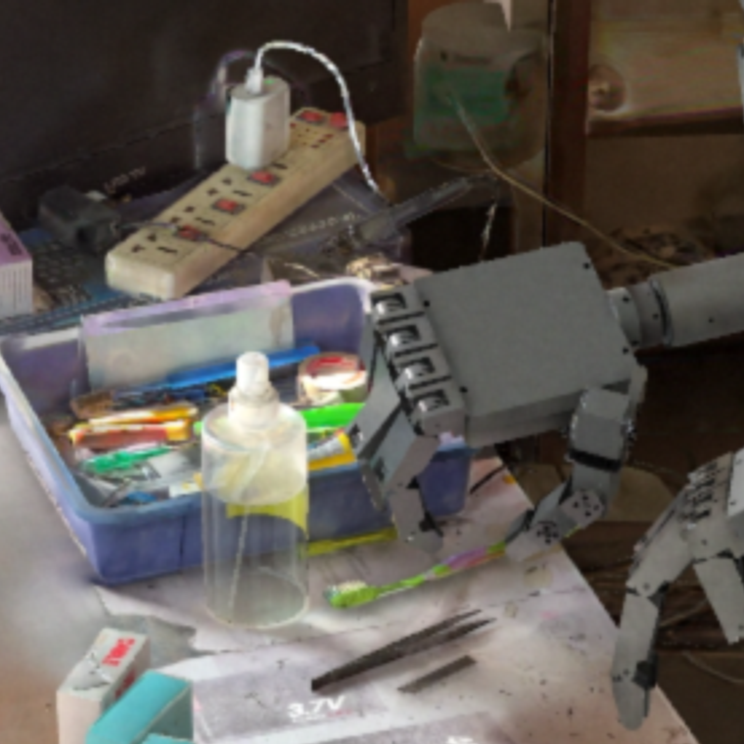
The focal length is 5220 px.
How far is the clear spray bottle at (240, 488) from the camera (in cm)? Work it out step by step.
Physical size ≈ 6.9 cm
Endpoints: (202, 488), (308, 488)
Size in the image = 308 − 202 = 106 px
Distance = focal length × physical size ÷ size in the image = 5220 × 6.9 ÷ 106 = 339.8 cm
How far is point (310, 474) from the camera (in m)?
3.46
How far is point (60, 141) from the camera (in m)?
3.81
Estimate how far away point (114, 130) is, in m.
3.84
